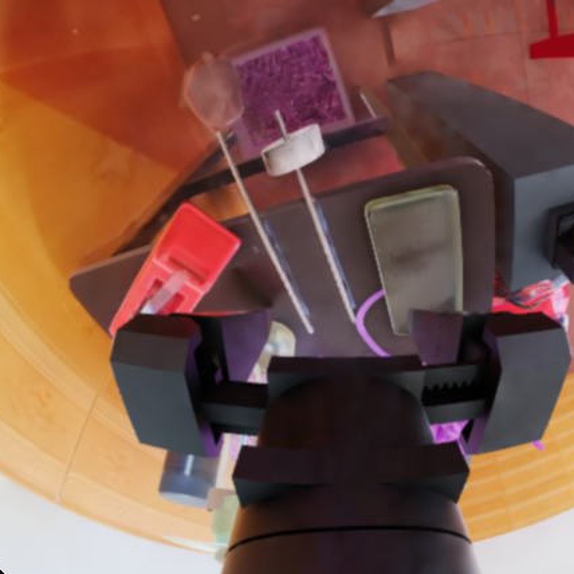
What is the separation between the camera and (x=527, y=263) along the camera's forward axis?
269 mm

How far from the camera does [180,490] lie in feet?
0.883

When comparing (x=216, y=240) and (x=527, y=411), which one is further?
(x=216, y=240)

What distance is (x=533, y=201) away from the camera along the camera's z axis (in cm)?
22.4

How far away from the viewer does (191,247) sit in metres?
0.240

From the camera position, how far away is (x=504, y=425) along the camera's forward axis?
100mm

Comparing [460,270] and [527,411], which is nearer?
[527,411]

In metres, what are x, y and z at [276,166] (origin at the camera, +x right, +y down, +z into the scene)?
(-0.008, -0.085, 0.221)

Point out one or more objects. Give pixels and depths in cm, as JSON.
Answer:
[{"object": "translucent pinkish-brown slab", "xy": [204, 85], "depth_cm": 66.1}, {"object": "tape roll", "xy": [283, 156], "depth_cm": 21.3}]

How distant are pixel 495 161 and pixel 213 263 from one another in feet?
0.887

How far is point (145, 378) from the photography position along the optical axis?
11.2 cm

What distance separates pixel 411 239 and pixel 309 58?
68.7 centimetres

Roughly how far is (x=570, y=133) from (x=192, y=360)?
1.325 feet

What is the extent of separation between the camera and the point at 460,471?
0.053 m

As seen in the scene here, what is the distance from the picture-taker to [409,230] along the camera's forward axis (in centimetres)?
24.3

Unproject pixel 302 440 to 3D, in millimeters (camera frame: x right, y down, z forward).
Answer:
(3, 37, 72)

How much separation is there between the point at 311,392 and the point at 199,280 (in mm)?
168
